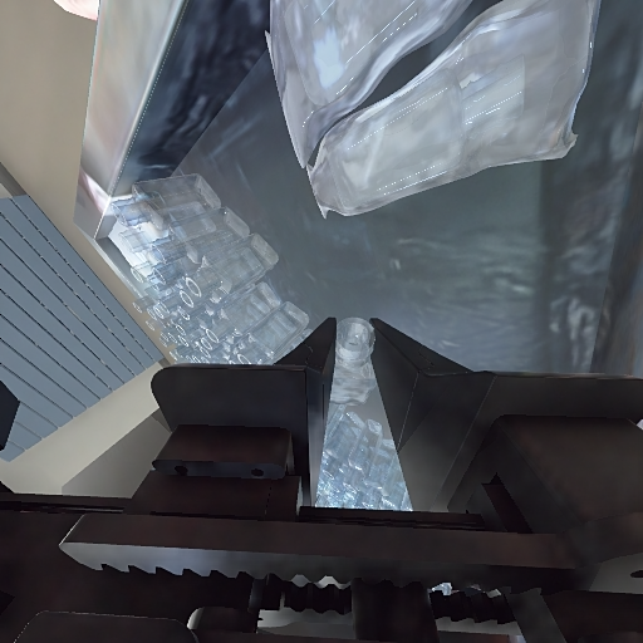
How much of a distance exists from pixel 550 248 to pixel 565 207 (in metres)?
0.019

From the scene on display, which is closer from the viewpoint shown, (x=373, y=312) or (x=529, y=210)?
(x=529, y=210)

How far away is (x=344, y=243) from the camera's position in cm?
17.2

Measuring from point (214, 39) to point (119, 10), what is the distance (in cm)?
4.7

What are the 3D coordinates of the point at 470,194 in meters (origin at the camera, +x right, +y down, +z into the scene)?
(0.079, -0.067, 0.117)

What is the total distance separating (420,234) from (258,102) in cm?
13.9

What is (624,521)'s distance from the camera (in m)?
0.025

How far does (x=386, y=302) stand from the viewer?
0.182m

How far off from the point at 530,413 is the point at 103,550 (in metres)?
0.068

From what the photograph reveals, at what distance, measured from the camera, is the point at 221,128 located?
17.3 centimetres

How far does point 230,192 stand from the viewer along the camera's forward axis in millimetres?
205

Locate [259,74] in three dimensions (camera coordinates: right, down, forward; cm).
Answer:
(-3.9, -15.4, 13.8)

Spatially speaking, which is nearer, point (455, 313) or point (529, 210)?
point (529, 210)

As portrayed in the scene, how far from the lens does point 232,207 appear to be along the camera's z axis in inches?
8.44

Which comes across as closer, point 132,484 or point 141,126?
point 141,126

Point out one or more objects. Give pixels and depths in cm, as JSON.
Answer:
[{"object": "clear bottle", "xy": [150, 202], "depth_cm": 17.5}, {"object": "silvery plastic packet", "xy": [510, 101], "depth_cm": 7.9}]

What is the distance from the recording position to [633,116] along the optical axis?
3.19 inches

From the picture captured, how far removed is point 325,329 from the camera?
0.297 ft
